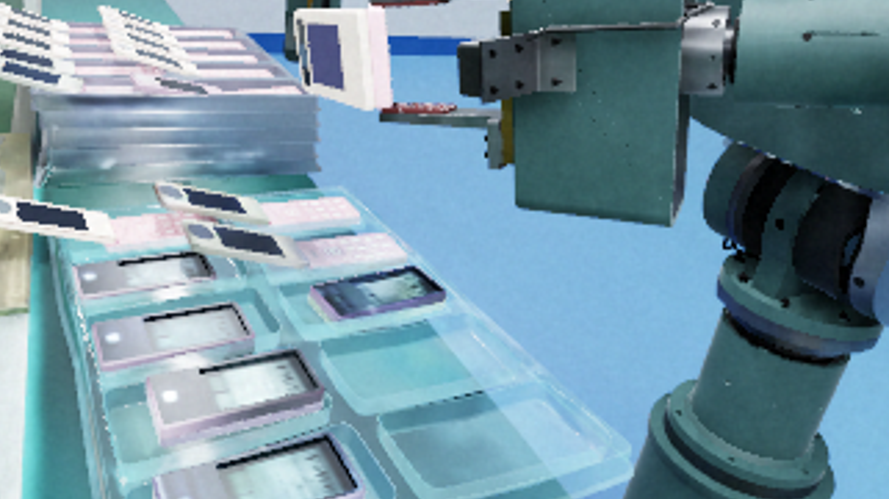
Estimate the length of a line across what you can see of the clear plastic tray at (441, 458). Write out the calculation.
Actual span ≈ 30.6 cm
Edge pixels: (86, 444), (525, 349)
Apparent span = √((525 − 86)² + (444 − 349)²) = 449 px
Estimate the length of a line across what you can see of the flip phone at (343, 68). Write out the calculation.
Actual span ≈ 5.3 cm
Edge pixels: (338, 8), (347, 104)
Apparent span = √((347 − 338)² + (104 − 8)²) = 96 px
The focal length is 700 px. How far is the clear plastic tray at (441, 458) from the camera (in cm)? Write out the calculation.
Distance from the camera = focal length × actual span / apparent span = 700 × 30.6 / 449 = 47.7 cm
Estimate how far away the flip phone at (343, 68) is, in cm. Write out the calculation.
Distance from the camera = focal length × actual span / apparent span = 700 × 5.3 / 96 = 38.6 cm
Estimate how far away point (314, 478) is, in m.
0.395
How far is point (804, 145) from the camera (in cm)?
46.5
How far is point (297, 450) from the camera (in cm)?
41.3
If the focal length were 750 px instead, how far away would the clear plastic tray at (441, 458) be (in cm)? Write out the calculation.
Distance from the camera = focal length × actual span / apparent span = 750 × 30.6 / 449 = 51.1 cm
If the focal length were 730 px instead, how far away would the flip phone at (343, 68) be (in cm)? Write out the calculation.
Distance from the camera = focal length × actual span / apparent span = 730 × 5.3 / 96 = 40.3 cm
